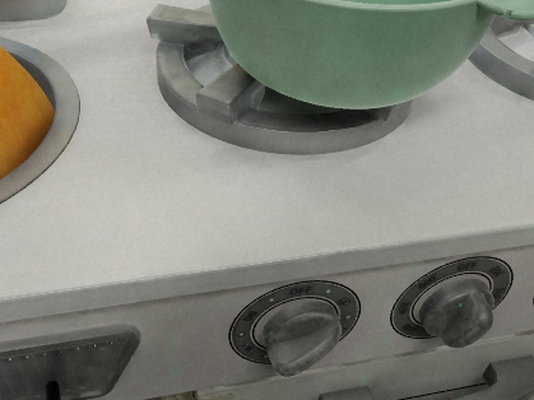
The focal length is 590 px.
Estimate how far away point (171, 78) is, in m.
0.27
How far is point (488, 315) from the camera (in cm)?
25.1
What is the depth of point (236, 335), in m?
0.25
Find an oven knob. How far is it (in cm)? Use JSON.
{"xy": [446, 311], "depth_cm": 26.0}
